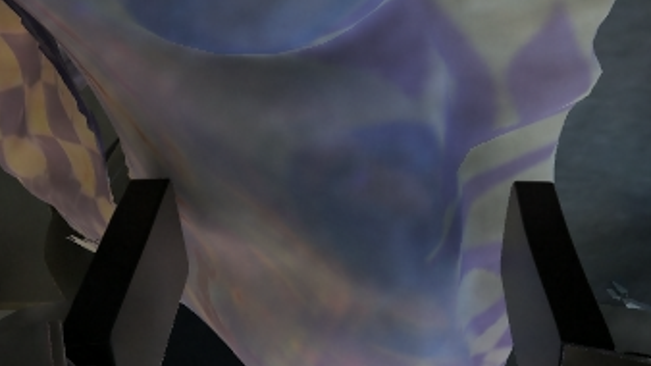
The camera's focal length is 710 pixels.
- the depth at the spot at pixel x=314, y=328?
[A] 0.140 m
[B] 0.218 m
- A
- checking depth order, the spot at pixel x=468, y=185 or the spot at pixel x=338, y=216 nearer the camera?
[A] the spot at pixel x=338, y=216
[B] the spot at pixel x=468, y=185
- A
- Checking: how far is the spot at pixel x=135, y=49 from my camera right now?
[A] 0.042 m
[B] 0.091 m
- B
